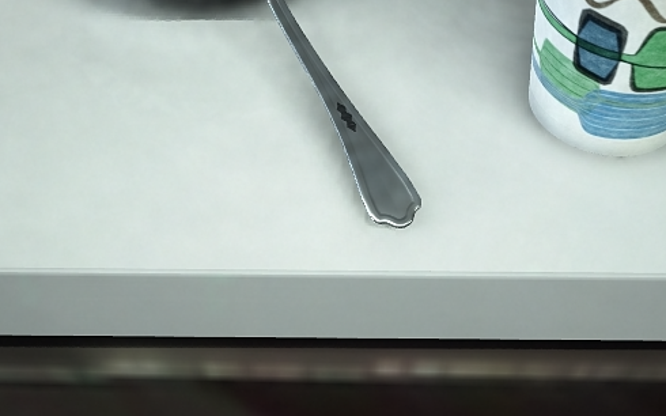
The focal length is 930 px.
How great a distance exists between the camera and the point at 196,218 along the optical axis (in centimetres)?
32.1

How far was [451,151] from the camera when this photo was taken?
1.126 ft

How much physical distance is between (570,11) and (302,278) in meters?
0.123

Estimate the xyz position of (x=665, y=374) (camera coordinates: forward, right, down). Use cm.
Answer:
(37.4, 13.5, 6.8)

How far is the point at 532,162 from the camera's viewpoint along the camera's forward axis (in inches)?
13.37

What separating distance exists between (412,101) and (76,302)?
14.7 cm

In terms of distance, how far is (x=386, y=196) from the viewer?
31.8 centimetres

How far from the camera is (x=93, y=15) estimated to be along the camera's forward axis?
0.398m

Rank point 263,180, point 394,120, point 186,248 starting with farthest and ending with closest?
point 394,120
point 263,180
point 186,248

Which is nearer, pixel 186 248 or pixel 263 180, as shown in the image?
pixel 186 248

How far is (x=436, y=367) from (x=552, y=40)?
13.8 cm

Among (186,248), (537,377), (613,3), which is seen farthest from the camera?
(537,377)

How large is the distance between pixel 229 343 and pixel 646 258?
16.0 centimetres

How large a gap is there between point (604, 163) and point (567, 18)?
0.061 meters

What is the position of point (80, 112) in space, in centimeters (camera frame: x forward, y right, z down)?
(35.7, -9.7, -3.7)

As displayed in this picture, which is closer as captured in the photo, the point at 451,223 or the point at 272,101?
the point at 451,223

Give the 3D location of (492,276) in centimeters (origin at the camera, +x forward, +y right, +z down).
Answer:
(30.5, 5.3, 2.3)

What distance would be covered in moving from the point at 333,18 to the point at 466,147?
0.093 meters

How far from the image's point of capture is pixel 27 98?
36.2 cm

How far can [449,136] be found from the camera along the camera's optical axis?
1.144ft

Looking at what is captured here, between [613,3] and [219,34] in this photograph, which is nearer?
[613,3]

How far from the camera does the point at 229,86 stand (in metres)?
0.368

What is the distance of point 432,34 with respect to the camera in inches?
15.36
